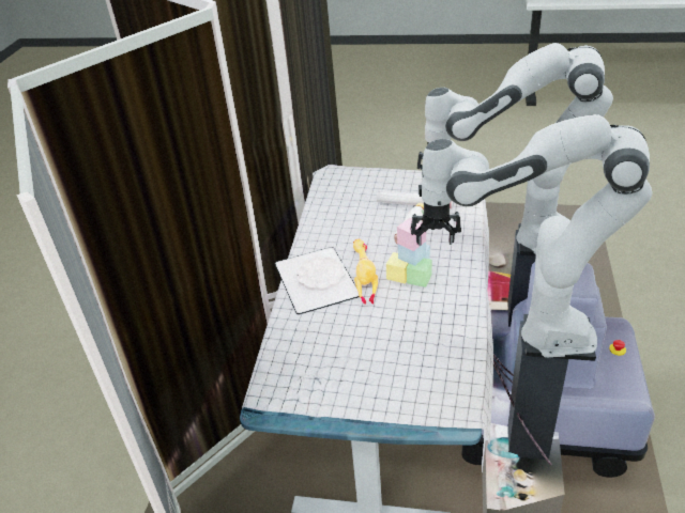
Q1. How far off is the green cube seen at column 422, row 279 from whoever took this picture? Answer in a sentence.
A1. Along the camera's viewing axis, the green cube seen at column 422, row 279 is 233 cm out.

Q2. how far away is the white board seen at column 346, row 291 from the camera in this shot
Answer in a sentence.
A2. From the look of it, the white board seen at column 346, row 291 is 235 cm from the camera.

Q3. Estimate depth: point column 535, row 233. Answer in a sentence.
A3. The z-distance from the camera to point column 535, row 233 is 240 cm.

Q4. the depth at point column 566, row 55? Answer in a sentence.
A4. The camera sees point column 566, row 55 at a depth of 205 cm.

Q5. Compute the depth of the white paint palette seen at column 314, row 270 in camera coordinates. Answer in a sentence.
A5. The depth at the white paint palette seen at column 314, row 270 is 244 cm.

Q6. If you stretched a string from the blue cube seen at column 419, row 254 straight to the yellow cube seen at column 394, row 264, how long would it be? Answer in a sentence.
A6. The 3D distance between the blue cube seen at column 419, row 254 and the yellow cube seen at column 394, row 264 comes to 9 cm.

